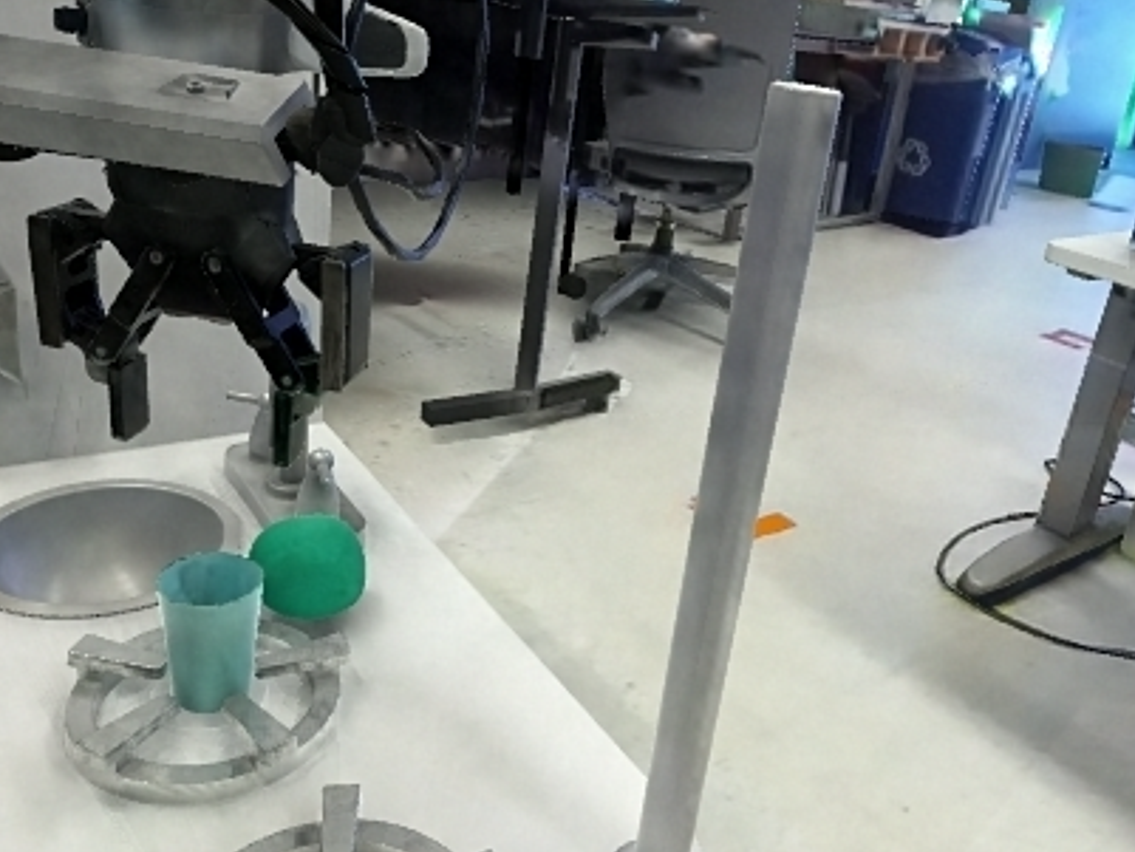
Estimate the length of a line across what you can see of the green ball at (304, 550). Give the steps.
Real span: about 6.2 cm
Edge pixels: (293, 515), (325, 616)
Span in the image = sqrt((325 - 293)^2 + (616 - 515)^2) = 106 px
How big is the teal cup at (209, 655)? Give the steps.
Real span: about 7.9 cm
Edge pixels: (209, 551), (209, 713)
Span in the image = 713 - 551 = 162 px
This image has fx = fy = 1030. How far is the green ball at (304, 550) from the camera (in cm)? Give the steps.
Depth = focal length * real span / span in the image = 1030 * 6.2 / 106 = 60.2 cm
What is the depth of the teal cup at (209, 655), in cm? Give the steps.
Depth = focal length * real span / span in the image = 1030 * 7.9 / 162 = 50.2 cm
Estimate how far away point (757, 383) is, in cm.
37.8
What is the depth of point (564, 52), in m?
1.759
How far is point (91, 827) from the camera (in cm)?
45.8
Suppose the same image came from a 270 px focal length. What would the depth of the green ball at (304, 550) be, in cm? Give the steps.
Depth = focal length * real span / span in the image = 270 * 6.2 / 106 = 15.8 cm
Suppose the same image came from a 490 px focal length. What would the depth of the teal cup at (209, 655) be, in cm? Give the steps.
Depth = focal length * real span / span in the image = 490 * 7.9 / 162 = 23.9 cm
